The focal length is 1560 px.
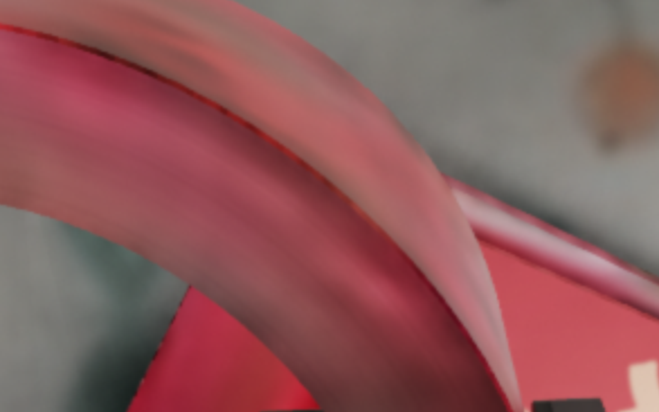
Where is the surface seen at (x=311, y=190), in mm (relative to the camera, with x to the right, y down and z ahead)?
(-1, -1, 128)

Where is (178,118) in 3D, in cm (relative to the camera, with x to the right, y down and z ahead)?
(-1.2, -0.7, 12.7)

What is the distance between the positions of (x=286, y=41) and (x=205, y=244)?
0.04 meters

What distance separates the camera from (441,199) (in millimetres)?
163

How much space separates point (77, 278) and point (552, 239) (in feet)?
0.26

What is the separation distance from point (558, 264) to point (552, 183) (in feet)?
0.05

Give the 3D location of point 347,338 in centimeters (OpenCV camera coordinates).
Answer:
(0.2, 1.1, 13.1)

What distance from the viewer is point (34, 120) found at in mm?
127

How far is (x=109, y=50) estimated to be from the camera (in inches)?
5.00

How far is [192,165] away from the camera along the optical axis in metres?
0.13

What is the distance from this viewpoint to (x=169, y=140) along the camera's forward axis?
0.417ft

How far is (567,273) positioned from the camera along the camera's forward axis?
244mm

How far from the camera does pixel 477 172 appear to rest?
252 millimetres

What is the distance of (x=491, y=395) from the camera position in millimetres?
131

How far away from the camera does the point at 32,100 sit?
12.7cm
